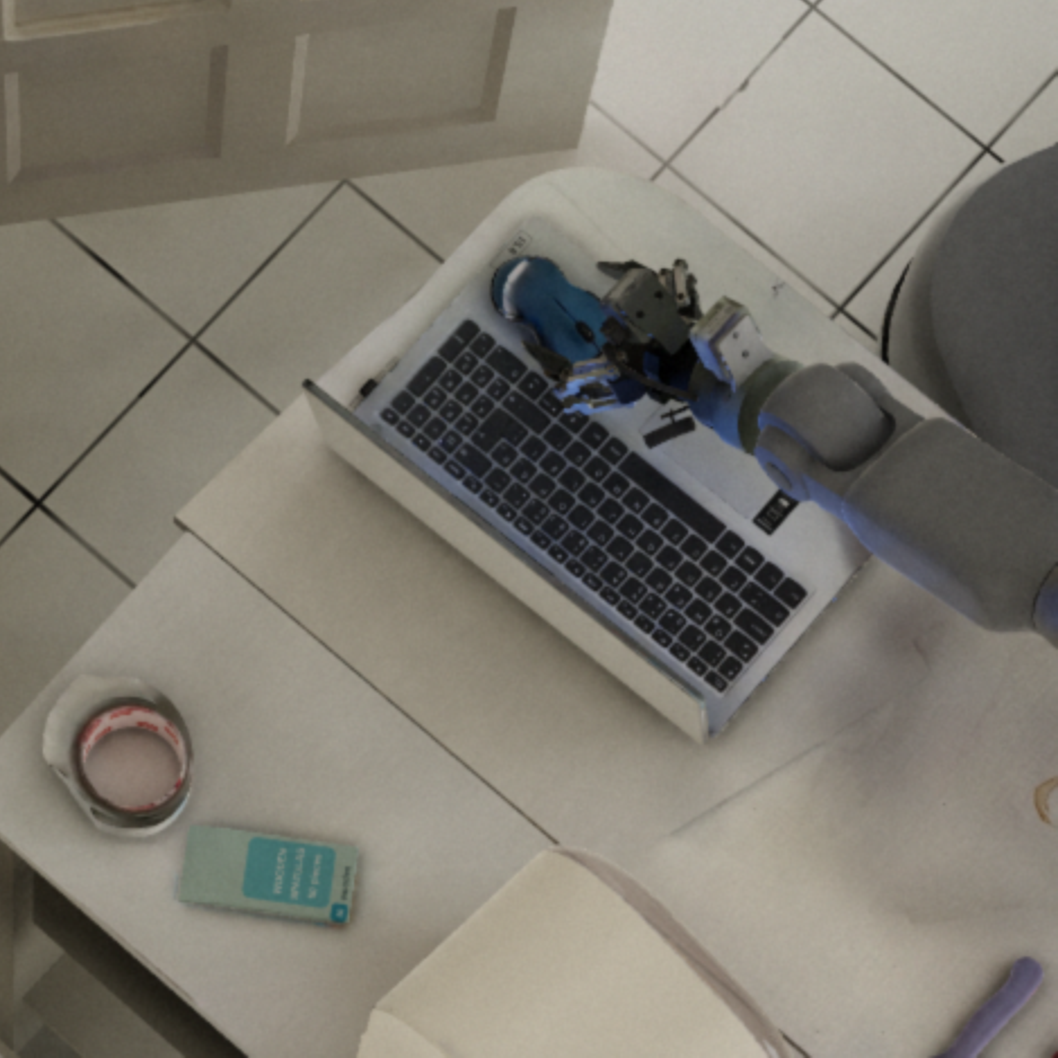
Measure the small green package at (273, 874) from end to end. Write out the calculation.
Real span ≈ 12.6 cm
Endpoints: (183, 862), (354, 885)
Apparent span = √((354 − 183)² + (885 − 862)²) = 173 px
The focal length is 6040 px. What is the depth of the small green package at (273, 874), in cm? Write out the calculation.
Depth = focal length × real span ÷ apparent span = 6040 × 12.6 ÷ 173 = 439.9 cm
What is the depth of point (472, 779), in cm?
443.7
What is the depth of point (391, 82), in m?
5.178
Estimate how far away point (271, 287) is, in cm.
535.0
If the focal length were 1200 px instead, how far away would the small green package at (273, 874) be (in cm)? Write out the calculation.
Depth = focal length × real span ÷ apparent span = 1200 × 12.6 ÷ 173 = 87.4 cm
